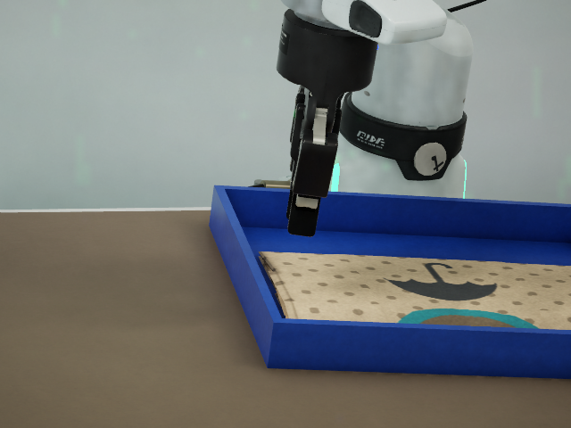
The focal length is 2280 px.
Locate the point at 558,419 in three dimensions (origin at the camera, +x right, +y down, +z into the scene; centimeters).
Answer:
(20.7, 15.6, 172.6)

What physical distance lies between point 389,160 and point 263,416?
57.7cm

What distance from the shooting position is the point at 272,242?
197.5 centimetres

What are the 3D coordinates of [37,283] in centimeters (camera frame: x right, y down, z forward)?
(-20.1, 5.6, 184.0)

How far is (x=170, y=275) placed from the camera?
189.1 centimetres

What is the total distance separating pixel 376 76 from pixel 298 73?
1.481 ft

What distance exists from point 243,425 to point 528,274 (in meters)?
0.40

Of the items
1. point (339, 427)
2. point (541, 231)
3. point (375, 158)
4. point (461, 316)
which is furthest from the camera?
point (375, 158)

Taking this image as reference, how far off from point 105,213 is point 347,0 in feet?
1.33

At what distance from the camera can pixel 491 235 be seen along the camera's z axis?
205.0 centimetres

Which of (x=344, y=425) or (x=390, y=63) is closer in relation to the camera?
(x=344, y=425)

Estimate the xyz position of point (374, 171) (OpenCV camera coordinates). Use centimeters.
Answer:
(8.6, -4.1, 220.1)

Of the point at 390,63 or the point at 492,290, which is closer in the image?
the point at 492,290

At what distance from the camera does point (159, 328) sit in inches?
70.37

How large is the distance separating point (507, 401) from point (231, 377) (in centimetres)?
21.3

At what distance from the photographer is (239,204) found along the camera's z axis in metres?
1.99

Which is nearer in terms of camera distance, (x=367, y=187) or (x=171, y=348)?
(x=171, y=348)

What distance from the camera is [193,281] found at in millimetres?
1885

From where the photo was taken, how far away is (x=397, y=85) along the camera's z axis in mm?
2167

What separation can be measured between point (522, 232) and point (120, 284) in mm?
402

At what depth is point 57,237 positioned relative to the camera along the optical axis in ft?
6.35

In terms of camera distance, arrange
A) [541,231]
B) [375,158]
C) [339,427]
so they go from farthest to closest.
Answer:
[375,158] → [541,231] → [339,427]

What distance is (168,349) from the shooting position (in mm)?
1754
